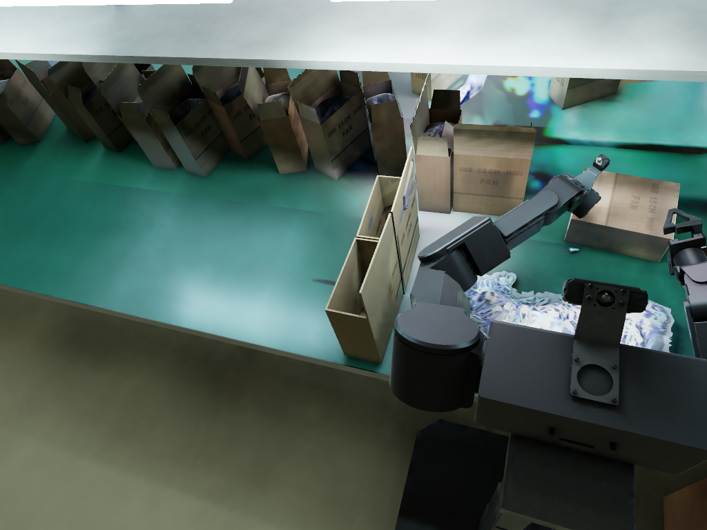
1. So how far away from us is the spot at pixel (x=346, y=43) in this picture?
~1.00 metres
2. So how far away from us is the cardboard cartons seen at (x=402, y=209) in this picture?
~1.10 metres
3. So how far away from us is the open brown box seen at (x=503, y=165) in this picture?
~1.22 metres
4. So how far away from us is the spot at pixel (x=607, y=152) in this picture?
~1.45 metres
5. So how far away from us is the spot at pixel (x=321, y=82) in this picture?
~1.46 metres
